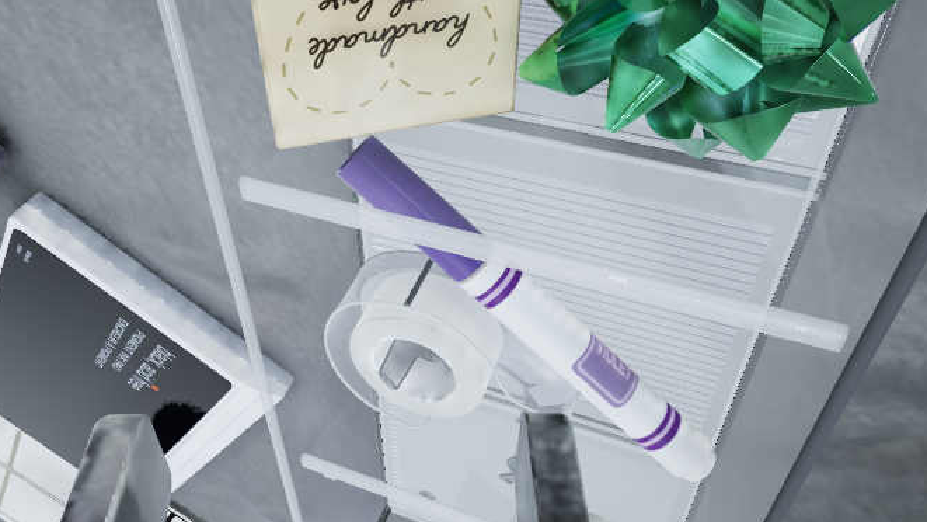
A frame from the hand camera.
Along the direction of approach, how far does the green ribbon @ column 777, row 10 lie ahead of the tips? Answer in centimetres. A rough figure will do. 5 cm.
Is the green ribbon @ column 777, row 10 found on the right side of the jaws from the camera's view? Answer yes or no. Yes.
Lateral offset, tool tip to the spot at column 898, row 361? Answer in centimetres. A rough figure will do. Right 13 cm.
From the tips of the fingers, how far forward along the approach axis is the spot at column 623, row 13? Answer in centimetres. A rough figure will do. 7 cm.
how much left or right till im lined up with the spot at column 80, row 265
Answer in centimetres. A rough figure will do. Left 11 cm.
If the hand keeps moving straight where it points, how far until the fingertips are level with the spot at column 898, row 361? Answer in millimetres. 55 mm.
